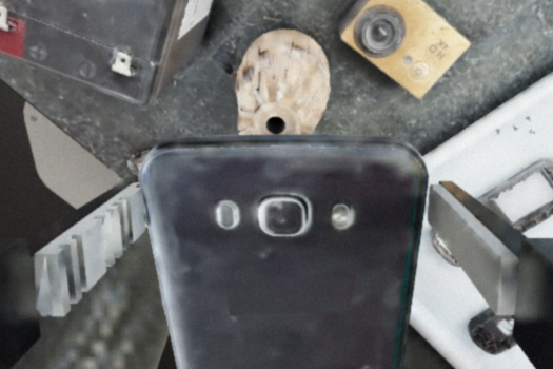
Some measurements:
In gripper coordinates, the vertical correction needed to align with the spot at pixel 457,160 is 3.1 centimeters down.
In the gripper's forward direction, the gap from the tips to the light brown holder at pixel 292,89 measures 9.0 centimeters.
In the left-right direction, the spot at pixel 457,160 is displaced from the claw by 10.9 centimeters to the right.
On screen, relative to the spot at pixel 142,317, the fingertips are higher.
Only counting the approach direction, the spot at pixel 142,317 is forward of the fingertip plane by 28.0 centimeters.
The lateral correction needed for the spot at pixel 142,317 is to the left.
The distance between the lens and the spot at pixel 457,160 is 28.7 centimeters.
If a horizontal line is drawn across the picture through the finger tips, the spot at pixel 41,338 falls below it.
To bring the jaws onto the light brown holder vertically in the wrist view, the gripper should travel 2.5 centimeters up.
